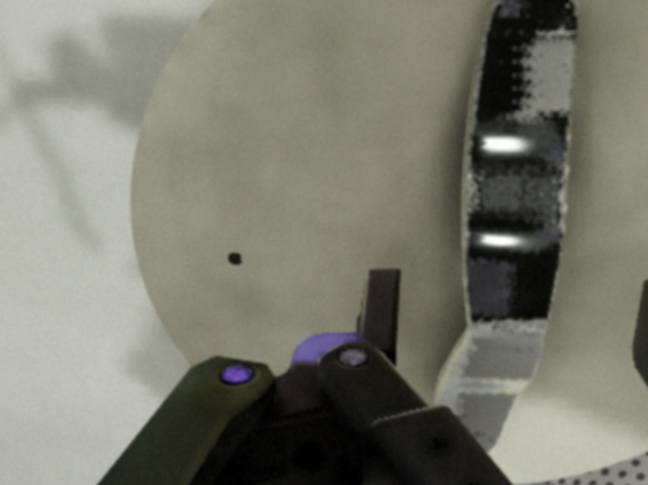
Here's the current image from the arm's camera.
[INFO] the point at (259,355) depth (from camera) (m): 0.228
[INFO] the point at (572,293) distance to camera (m): 0.203
[INFO] distance camera to the point at (148,270) (m): 0.214
[INFO] distance camera to the point at (153,197) (m): 0.199
[INFO] depth offset the point at (75,227) relative to the point at (279,0) (m): 0.185
[INFO] the point at (332,401) distance from viewpoint (m): 0.114
